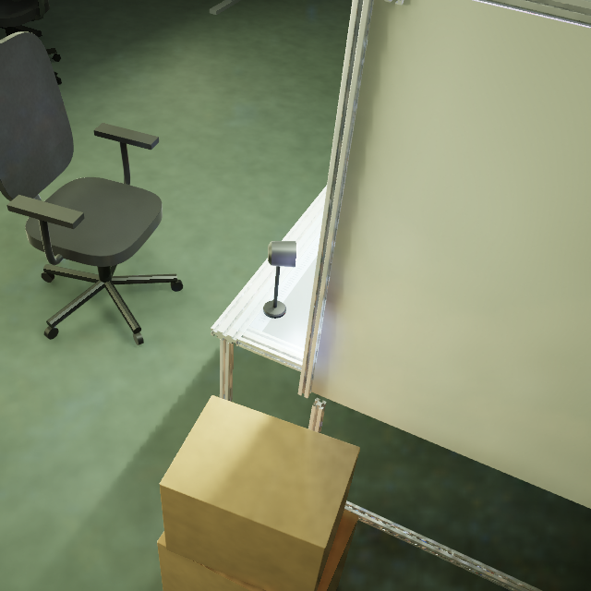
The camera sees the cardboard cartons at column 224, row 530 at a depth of 1.53 metres.
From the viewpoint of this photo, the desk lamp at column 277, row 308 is 1.90 metres away.
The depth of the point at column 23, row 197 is 2.36 metres.
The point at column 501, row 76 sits 1.09 metres from the camera.
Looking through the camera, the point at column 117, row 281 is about 2.92 metres away.
